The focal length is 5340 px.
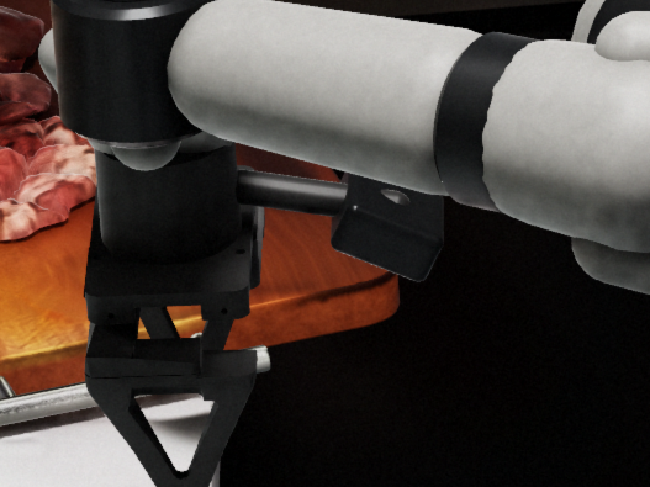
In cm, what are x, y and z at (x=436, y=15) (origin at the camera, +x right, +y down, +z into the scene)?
(6.0, -12.3, 289.4)

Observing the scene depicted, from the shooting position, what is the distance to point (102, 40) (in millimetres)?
1986

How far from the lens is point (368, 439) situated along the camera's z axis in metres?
2.991

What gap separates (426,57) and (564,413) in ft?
3.537

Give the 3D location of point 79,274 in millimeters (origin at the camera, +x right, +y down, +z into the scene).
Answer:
(-115, 14, 2505)

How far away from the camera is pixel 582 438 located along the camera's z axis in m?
2.997

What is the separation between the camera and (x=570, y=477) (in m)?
3.008

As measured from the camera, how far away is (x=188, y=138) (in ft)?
6.915

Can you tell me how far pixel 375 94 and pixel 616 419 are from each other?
108.2cm

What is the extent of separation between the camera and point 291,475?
9.842 ft

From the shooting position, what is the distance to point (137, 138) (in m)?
2.001

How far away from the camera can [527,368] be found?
297.4cm

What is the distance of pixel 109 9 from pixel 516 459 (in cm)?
105.6

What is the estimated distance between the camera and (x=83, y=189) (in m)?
2.565

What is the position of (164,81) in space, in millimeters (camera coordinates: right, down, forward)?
(-60, -60, 1993)

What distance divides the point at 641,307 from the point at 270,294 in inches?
20.68
